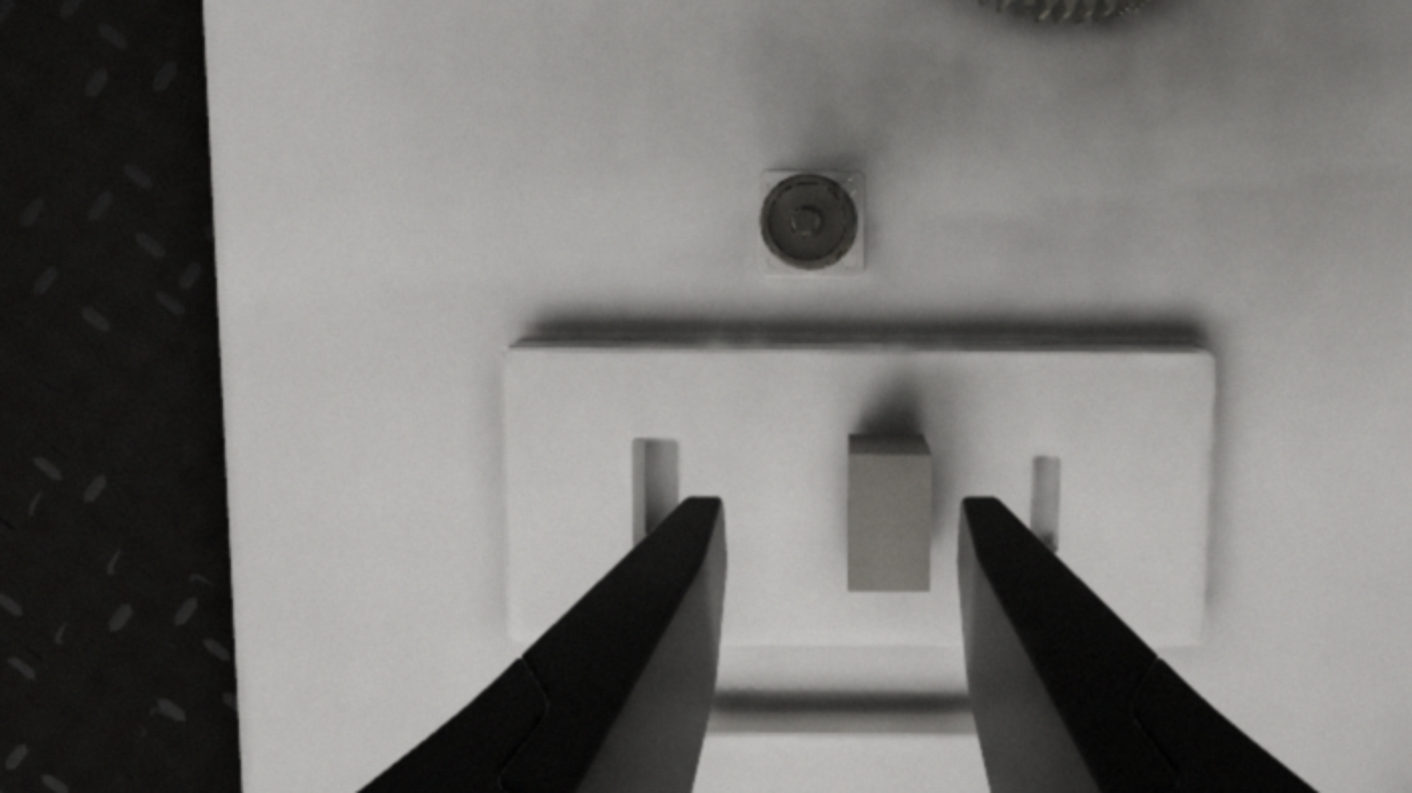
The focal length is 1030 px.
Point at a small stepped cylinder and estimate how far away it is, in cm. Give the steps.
Position in the image: (796, 223)
Endpoints: (759, 222), (857, 222)
Size in the image = 857 − 759 = 98 px
Actual size ≈ 1.4 cm
Distance = focal length × actual size / size in the image = 1030 × 1.4 / 98 = 14.7 cm
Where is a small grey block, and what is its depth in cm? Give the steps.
Position in the image: (902, 478)
Endpoints: (889, 434), (889, 591)
Size in the image = 591 − 434 = 157 px
Actual size ≈ 2.5 cm
Distance = focal length × actual size / size in the image = 1030 × 2.5 / 157 = 16.4 cm
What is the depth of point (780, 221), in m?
0.148
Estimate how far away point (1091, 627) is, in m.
0.090
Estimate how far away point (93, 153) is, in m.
0.178
